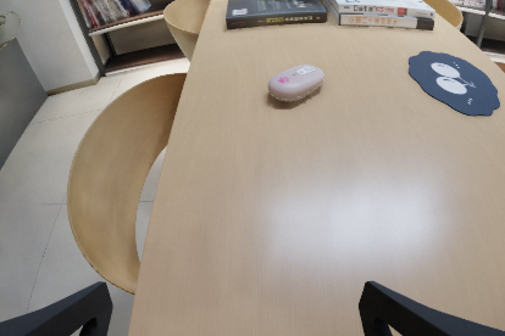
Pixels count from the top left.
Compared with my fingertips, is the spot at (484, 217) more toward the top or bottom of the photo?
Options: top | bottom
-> top
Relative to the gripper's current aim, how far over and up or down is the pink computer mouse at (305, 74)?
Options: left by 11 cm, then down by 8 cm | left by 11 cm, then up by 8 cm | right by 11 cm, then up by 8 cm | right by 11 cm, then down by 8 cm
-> right by 11 cm, then up by 8 cm
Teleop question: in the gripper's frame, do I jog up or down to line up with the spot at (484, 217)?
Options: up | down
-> down
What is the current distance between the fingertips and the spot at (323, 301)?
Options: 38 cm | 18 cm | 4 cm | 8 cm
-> 18 cm
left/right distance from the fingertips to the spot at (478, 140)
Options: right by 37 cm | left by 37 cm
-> right by 37 cm
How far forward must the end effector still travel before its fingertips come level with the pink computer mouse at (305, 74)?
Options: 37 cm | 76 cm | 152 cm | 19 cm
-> 37 cm
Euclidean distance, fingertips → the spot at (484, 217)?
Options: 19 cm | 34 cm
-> 34 cm
